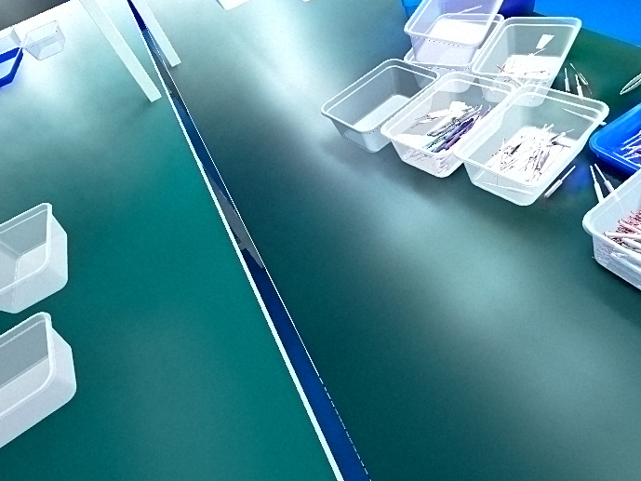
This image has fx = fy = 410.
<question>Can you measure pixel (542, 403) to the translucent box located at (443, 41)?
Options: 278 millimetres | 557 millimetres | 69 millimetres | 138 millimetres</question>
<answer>557 millimetres</answer>
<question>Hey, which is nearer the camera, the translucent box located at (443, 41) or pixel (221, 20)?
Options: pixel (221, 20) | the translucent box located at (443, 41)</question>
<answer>the translucent box located at (443, 41)</answer>
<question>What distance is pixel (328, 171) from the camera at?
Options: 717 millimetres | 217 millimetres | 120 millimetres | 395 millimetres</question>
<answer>717 millimetres</answer>
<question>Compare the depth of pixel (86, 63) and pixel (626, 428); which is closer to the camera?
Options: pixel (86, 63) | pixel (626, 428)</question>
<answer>pixel (626, 428)</answer>
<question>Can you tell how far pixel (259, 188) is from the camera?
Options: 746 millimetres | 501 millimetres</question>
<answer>746 millimetres</answer>
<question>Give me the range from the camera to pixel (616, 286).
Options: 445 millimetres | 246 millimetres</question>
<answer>445 millimetres</answer>
